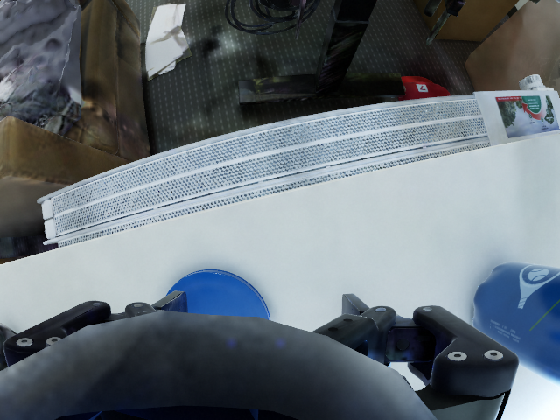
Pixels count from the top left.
Prompt: Tell me the distance from the camera to the paper @ (161,48).
Response: approximately 98.7 cm

Prompt: If I'm looking through this camera, how far away is the surface at (46,150)?
Response: approximately 37.7 cm

Prompt: Please determine how far apart the surface at (385,321) and the paper @ (161,48) are.
Response: approximately 128.3 cm

Prompt: How far does the camera sit from the surface at (194,63)?
Response: approximately 98.7 cm

Prompt: does the camera sit more than 40 cm from the surface at (215,305)
Answer yes or no.
Response: no

Prompt: From where this photo was taken, how far away is the surface at (234,45)?
Response: approximately 98.8 cm

Prompt: Compare the depth of the surface at (11,343) and the surface at (385,321). Which is farther?
Response: the surface at (385,321)

